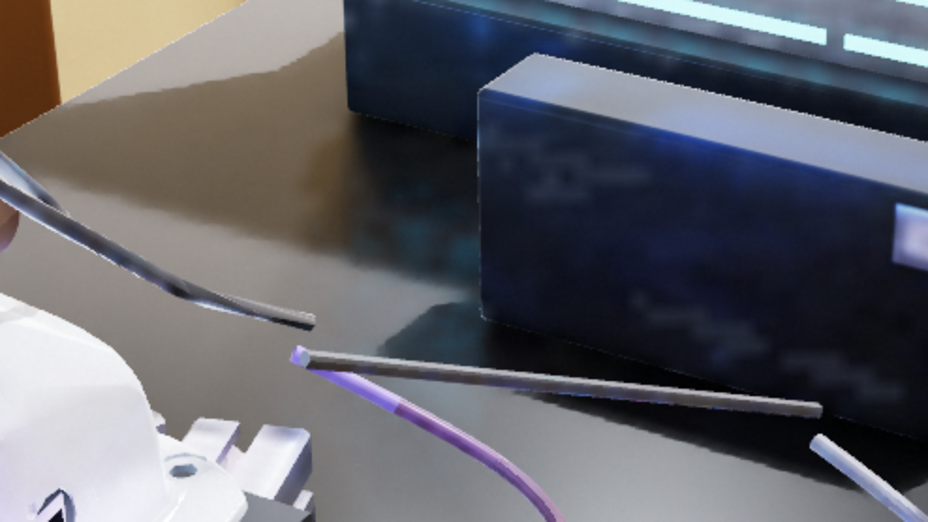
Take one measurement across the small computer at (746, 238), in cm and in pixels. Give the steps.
Real span ≈ 10.8 cm
Edges: (712, 382), (777, 107)
Apparent span = √((777 − 712)² + (382 − 107)²) = 283 px
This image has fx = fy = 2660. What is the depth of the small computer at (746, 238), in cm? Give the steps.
Depth = focal length × real span / apparent span = 2660 × 10.8 / 283 = 101.5 cm
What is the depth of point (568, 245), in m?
1.027
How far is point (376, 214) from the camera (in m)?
1.154
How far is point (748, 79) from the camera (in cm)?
112.5
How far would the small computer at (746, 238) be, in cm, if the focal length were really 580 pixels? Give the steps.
Depth = focal length × real span / apparent span = 580 × 10.8 / 283 = 22.1 cm
